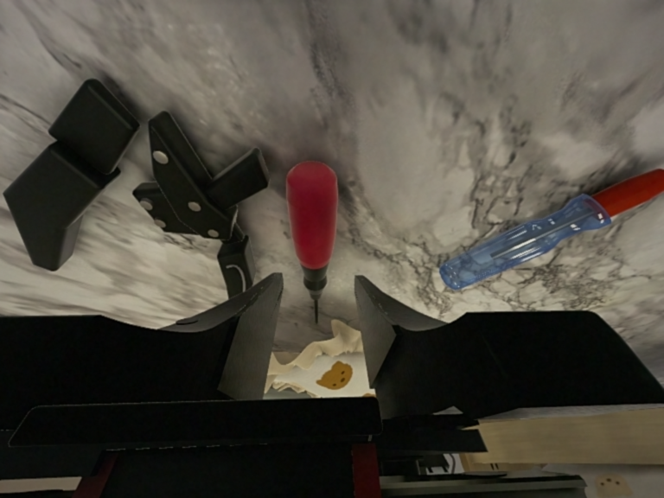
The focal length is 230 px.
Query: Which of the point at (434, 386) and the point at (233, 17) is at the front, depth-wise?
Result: I'd say the point at (434, 386).
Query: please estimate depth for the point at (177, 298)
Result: Depth: 0.205 m.
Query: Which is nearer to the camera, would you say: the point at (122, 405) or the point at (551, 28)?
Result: The point at (122, 405) sits closer.
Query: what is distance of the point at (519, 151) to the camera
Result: It's about 0.109 m away.
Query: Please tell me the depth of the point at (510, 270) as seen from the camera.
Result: 0.182 m.
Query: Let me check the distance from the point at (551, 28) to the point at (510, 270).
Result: Somewhere around 0.155 m.
